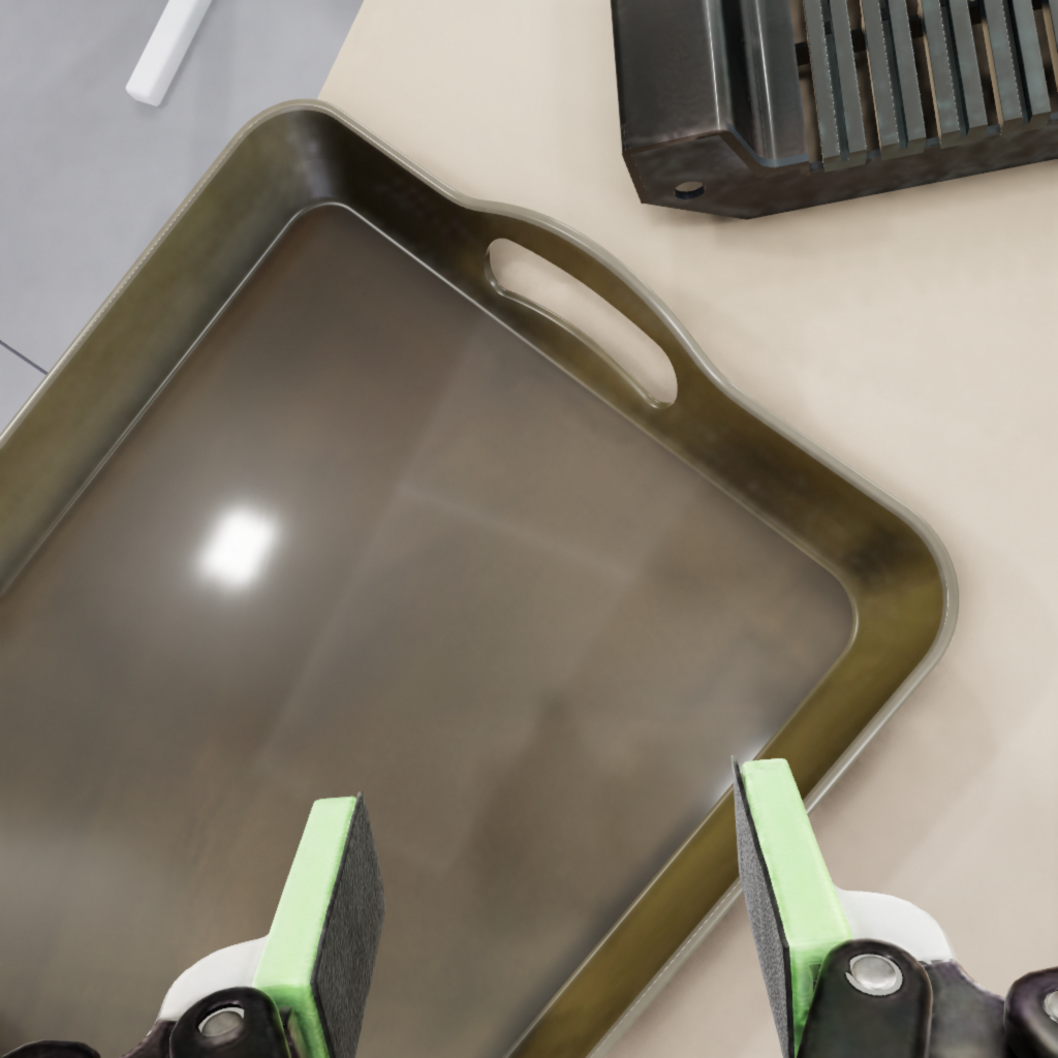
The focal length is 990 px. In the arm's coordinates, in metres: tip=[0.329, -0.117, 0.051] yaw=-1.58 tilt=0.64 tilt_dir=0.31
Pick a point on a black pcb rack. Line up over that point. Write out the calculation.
Black pcb rack: pixel (688, 63)
Where the gripper would land: (686, 779)
Error right in the picture ≈ 0.031 m
Error up in the picture ≈ 0.191 m
Picture right, in the arm's axes = (cos(yaw), sin(yaw)) = (cos(-1.58), sin(-1.58)) = (-0.009, -1.000)
Picture up, in the arm's axes = (-sin(yaw), cos(yaw)) = (1.000, -0.009)
Move = error right · picture right + error up · picture up = 0.031 · (-0.009, -1.000) + 0.191 · (1.000, -0.009) = (0.191, -0.033) m
Target = tip + move = (0.329, -0.117) + (0.191, -0.033) = (0.520, -0.150) m
Length of the move = √(0.191² + (-0.033)²) = 0.194 m
Lined up to begin with (within 0.02 m)? 0.194 ≥ 0.02, so no
